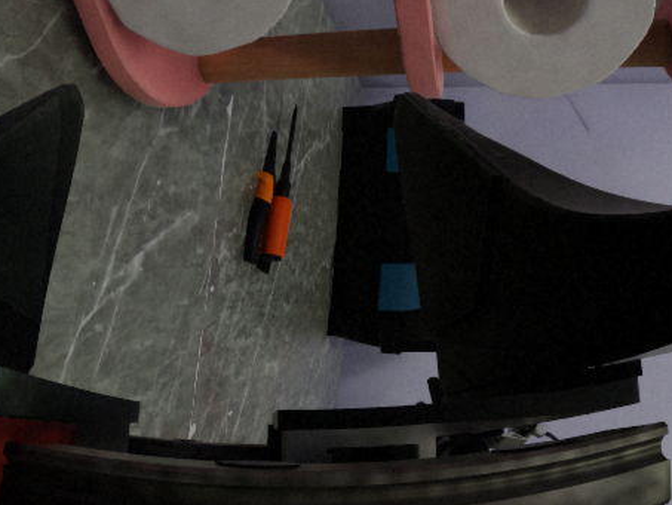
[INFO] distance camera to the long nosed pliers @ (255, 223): 0.526 metres
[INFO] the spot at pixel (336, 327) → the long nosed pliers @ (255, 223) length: 0.387 metres
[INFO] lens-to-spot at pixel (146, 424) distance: 0.374 metres
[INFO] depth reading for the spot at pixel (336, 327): 0.876 metres
